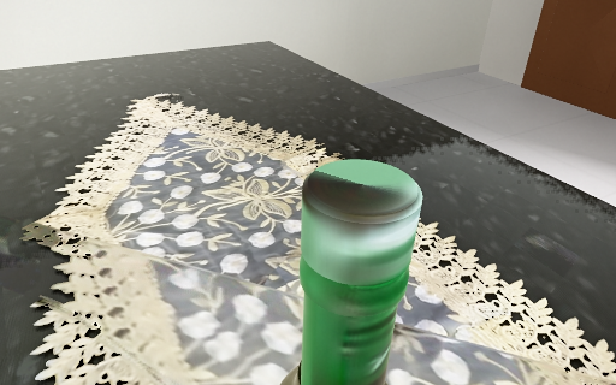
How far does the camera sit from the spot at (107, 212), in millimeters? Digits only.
497
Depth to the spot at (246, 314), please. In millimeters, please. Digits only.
377
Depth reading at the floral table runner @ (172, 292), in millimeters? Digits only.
396
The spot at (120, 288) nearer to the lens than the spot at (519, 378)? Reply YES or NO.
NO
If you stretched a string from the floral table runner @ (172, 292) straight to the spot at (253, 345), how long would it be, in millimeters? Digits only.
93
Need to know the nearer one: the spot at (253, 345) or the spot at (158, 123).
spot at (253, 345)
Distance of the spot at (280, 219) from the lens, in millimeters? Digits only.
495
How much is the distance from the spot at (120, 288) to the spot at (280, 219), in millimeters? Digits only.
173
